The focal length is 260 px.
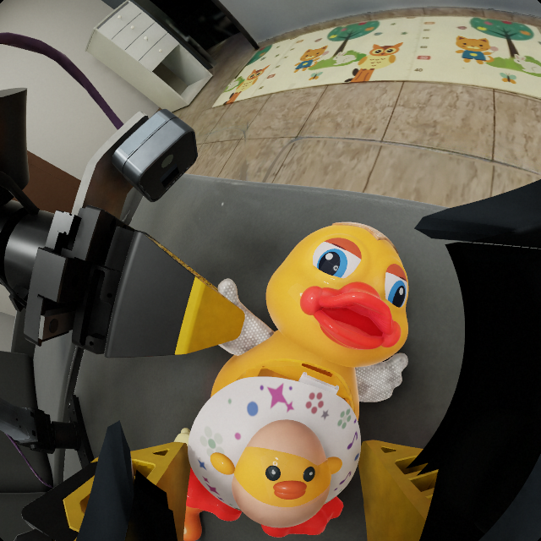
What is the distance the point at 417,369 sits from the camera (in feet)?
0.49

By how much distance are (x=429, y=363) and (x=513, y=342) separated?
0.559 ft

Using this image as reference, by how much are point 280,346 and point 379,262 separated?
63mm

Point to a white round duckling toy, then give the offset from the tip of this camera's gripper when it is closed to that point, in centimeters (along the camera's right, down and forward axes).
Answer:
[294,456], offset (0.5, -1.8, -2.3)

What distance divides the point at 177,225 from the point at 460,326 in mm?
367

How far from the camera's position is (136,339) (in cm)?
10.2

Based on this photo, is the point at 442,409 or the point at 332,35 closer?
the point at 442,409

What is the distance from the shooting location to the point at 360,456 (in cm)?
8.5

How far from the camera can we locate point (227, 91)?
1535 mm

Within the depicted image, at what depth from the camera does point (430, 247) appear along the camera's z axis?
0.551ft

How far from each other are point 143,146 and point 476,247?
135 millimetres

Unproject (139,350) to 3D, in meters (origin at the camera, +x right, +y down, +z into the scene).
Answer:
(-0.058, 0.035, 0.102)

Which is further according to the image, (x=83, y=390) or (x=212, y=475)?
(x=83, y=390)

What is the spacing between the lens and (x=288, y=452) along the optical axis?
2.54 inches

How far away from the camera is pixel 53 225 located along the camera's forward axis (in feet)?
0.28

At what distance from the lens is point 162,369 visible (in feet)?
0.96

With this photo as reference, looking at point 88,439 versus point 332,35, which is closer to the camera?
point 88,439

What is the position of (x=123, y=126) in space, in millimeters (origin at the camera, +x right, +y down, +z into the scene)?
(-76, -74, 106)
